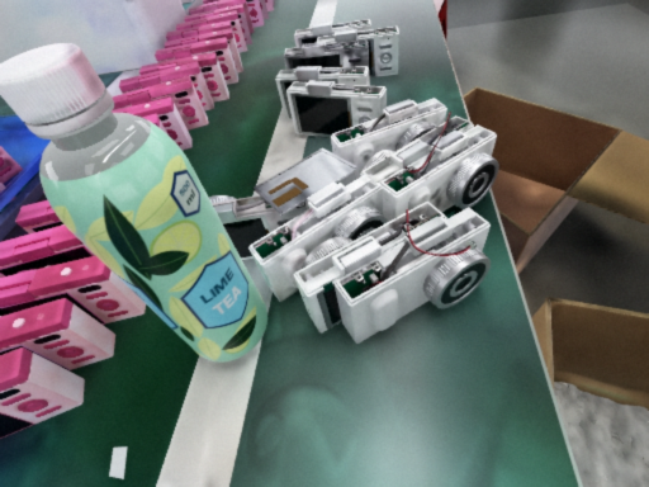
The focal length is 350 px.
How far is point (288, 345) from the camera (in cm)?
27.0
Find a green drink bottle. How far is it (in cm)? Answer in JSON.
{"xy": [214, 306], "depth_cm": 21.2}
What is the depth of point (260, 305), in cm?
26.3
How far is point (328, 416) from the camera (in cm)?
23.3
